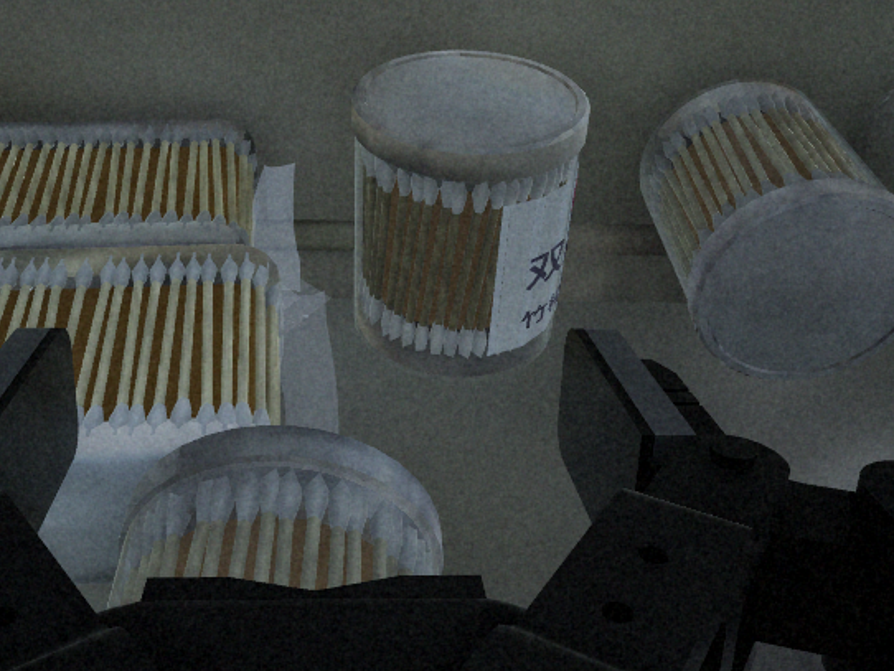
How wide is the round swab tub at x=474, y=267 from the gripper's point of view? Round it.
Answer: around 0.06m
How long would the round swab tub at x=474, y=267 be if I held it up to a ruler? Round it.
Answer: around 0.09m
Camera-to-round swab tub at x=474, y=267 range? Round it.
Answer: around 0.24m
